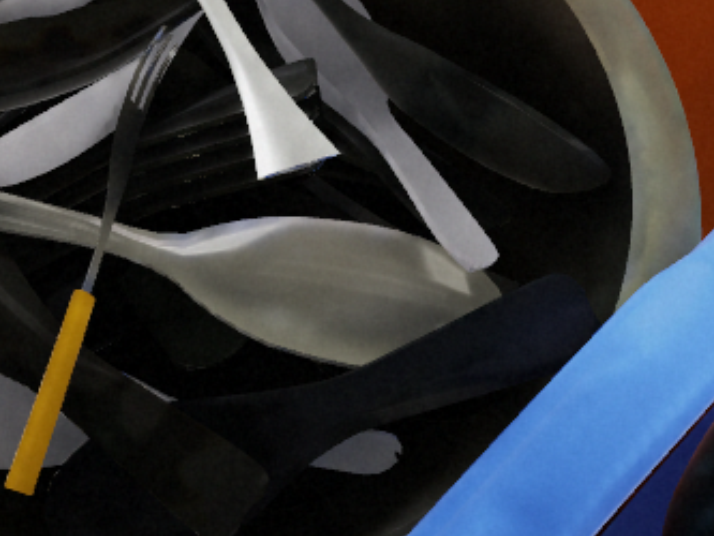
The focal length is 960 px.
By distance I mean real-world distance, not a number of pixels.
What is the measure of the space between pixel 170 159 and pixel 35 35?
0.223ft

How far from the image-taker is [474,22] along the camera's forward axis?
32.9cm

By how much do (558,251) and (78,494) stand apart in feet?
0.518

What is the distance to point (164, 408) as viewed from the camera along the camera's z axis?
9.55 inches

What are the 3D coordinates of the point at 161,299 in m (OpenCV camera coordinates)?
(-0.058, 0.009, 0.282)

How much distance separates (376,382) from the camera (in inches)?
10.07

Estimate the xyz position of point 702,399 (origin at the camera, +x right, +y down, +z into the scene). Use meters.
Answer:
(0.066, 0.027, 0.215)

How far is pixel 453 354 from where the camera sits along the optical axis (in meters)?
0.250

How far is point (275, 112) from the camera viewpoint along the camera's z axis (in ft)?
0.729

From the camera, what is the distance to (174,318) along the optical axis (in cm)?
27.7

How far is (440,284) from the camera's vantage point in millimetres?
281

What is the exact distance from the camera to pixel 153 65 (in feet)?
0.850

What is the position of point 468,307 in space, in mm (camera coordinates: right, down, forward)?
(28, 12, 278)

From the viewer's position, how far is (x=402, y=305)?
28.1 cm
